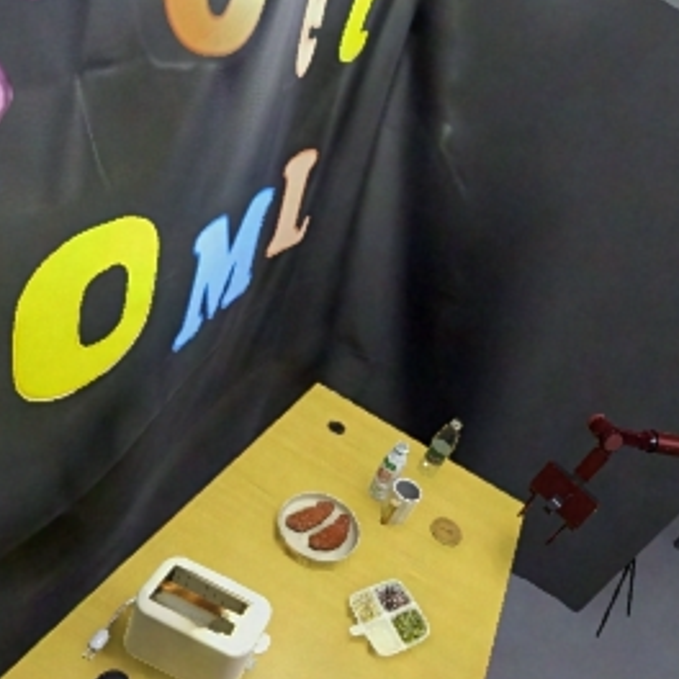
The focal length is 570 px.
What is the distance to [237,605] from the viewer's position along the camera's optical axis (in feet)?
3.446

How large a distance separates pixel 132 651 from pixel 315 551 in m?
0.452

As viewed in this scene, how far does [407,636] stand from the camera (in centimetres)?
122.6

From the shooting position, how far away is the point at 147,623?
38.86 inches

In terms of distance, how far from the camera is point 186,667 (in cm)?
100.8

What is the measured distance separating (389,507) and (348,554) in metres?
0.164

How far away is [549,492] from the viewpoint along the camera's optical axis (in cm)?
133.7

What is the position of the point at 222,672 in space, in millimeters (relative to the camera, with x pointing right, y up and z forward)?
(-204, -635, 980)

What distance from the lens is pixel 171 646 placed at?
0.995 meters

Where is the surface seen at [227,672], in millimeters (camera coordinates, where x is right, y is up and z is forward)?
(-195, -636, 979)

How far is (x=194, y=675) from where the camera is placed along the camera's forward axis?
1.011 metres

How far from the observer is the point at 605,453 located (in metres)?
1.288

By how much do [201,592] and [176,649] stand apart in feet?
0.345
